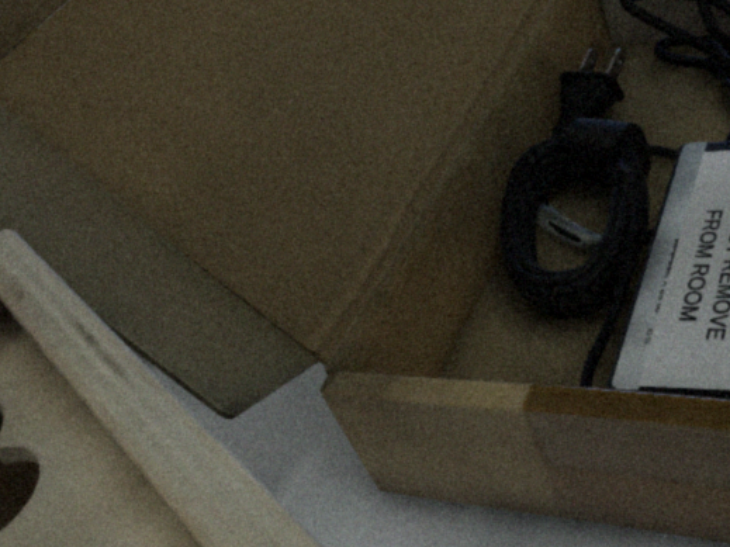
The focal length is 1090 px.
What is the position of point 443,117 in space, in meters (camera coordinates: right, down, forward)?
(0.027, -0.053, 0.365)

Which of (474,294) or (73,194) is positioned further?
(474,294)

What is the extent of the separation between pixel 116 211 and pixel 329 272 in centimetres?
6.3

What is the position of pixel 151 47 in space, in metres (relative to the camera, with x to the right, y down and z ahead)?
(-0.062, -0.066, 0.318)

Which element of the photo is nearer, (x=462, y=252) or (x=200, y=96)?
(x=200, y=96)

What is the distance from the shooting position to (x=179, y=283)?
287 millimetres

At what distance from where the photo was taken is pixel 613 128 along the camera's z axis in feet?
1.199

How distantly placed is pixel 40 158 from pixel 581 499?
0.165 meters

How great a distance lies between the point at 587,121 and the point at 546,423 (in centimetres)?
14.9

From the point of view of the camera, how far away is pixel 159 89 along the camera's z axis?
1.028ft

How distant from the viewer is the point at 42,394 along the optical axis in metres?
0.188

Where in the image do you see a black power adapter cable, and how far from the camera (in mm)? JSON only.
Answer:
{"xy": [622, 158], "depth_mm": 364}

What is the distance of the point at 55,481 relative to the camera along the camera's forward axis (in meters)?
0.169

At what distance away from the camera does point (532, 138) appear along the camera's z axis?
0.400 m

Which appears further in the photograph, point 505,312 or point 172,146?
point 505,312

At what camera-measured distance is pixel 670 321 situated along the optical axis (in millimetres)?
284

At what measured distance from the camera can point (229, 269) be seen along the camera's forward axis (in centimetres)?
30.0

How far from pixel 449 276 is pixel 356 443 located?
0.232ft
